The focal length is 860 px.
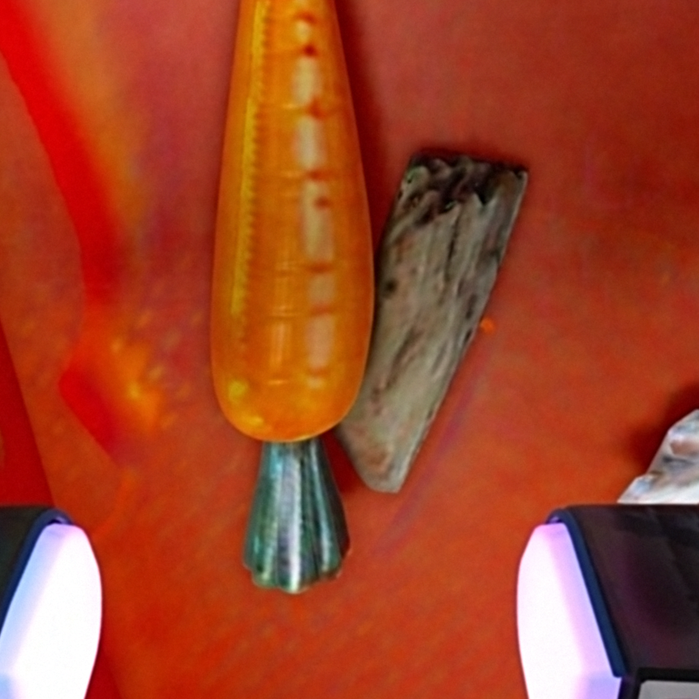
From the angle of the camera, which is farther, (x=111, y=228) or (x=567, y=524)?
(x=111, y=228)

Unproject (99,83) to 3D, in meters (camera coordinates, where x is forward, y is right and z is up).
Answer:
(0.146, -0.043, 0.046)

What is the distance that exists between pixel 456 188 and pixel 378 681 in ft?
0.405

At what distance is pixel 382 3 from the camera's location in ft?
0.455

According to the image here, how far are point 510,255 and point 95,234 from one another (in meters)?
0.077

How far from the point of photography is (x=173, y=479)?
0.599 feet

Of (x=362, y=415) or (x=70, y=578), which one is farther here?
(x=362, y=415)

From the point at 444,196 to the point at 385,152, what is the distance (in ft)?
0.045

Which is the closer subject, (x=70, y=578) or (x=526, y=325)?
(x=70, y=578)

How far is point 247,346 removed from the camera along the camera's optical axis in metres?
0.136

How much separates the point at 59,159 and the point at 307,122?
53mm

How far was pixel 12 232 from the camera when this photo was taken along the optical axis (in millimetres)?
158

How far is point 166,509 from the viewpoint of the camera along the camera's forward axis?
0.610 feet

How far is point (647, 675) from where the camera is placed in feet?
0.226

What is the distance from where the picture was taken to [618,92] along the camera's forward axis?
14.4 cm

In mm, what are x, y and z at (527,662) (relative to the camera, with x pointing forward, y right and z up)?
(94, 19, -34)

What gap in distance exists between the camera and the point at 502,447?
17.7cm
